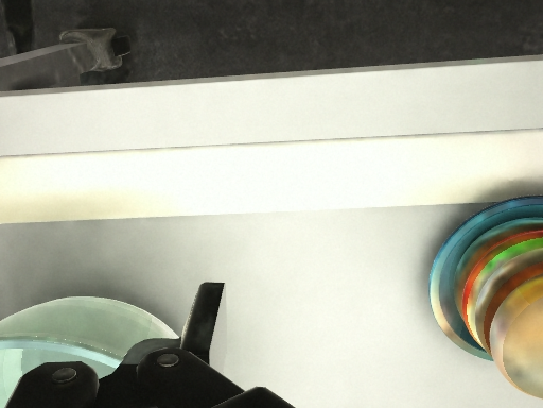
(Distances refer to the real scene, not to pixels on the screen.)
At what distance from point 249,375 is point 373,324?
78mm

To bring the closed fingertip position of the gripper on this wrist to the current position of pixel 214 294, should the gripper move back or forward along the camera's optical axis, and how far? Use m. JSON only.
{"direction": "back", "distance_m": 0.025}

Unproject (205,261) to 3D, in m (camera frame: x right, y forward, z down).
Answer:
(-0.035, 0.307, 0.031)

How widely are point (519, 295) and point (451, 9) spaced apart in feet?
2.853

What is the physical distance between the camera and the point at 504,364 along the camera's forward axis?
24.4cm

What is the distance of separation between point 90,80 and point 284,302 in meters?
0.870

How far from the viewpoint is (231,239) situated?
30.2 centimetres

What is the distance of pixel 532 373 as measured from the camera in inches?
9.54

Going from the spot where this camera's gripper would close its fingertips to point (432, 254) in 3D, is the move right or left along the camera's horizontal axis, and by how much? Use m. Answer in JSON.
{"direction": "right", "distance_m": 0.053}

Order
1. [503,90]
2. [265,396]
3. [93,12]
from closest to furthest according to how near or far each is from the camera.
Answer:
[265,396] → [503,90] → [93,12]

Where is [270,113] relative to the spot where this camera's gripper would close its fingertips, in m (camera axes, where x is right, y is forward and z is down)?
(-0.031, 0.108, -0.071)

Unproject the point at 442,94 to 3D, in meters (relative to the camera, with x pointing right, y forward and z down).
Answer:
(0.080, 0.270, -0.051)

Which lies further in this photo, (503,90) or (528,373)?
(503,90)

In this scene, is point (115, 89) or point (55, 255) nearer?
point (115, 89)

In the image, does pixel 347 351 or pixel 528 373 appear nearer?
pixel 528 373

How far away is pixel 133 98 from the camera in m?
0.277

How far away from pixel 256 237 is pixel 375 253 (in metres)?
0.063

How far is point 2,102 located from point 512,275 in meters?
0.250

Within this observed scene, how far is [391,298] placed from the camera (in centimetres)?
31.1

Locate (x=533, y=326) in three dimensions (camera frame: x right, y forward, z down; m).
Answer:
(0.107, 0.234, 0.050)

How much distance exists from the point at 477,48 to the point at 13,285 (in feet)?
3.021

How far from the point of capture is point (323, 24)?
1013 mm

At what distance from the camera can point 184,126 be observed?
28.1 centimetres

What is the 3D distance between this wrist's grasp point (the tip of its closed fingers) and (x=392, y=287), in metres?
0.145

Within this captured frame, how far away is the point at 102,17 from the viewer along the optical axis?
1023 millimetres

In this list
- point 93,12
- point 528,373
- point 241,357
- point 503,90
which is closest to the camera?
point 528,373

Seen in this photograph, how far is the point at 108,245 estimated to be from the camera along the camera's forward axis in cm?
30.6
